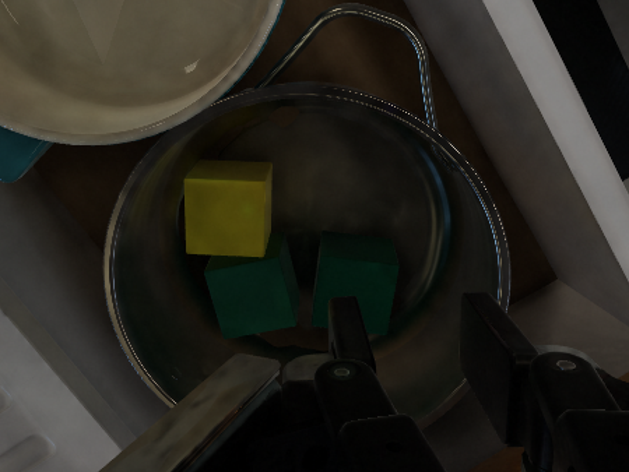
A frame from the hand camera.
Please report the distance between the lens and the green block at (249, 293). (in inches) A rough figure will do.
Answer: Approx. 10 in
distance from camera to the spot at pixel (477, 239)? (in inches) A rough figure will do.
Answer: Approx. 9 in
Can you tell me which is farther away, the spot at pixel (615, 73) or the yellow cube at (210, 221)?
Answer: The spot at pixel (615, 73)
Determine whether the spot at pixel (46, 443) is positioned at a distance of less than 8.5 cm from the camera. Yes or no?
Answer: No
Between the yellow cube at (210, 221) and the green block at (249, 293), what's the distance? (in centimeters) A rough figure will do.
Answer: Approx. 3 cm
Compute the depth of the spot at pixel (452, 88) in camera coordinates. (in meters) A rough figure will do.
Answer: Approx. 0.25 m
